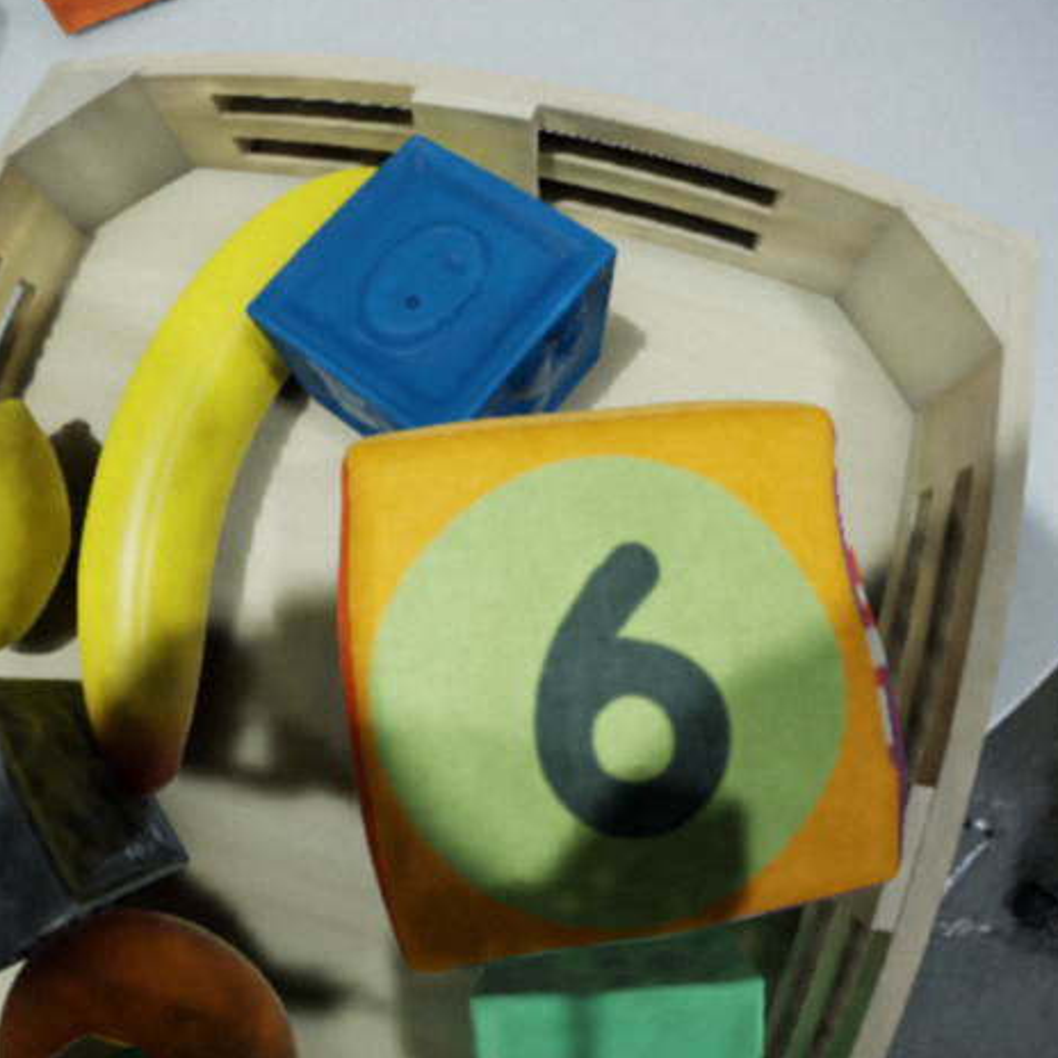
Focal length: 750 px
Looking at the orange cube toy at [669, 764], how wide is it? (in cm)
7.8 cm
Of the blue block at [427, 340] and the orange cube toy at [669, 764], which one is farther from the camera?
the blue block
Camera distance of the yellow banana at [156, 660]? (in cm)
15.1 cm
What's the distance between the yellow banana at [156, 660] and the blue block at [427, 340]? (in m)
0.092 m
